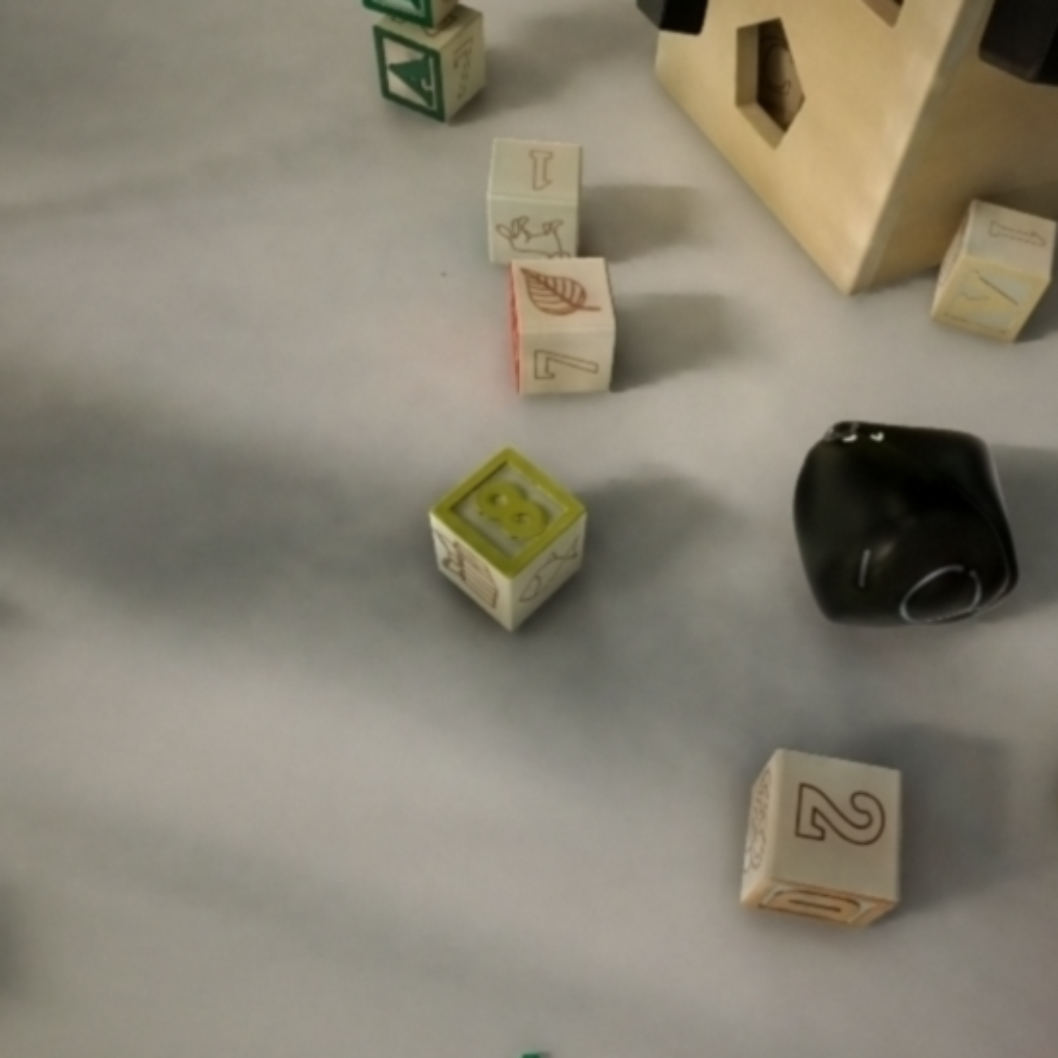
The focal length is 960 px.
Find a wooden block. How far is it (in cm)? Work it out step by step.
Position in the image: (803, 839)
Edge pixels: (748, 830), (899, 846)
Size in pixels = sqrt((899 - 748)^2 + (846 - 830)^2) = 152 px
True size ≈ 3.7 cm
Distance from the camera = focal length * true size / size in pixels = 960 * 3.7 / 152 = 23.4 cm
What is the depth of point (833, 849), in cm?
21.2
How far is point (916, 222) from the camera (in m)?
0.326
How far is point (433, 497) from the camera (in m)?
0.287
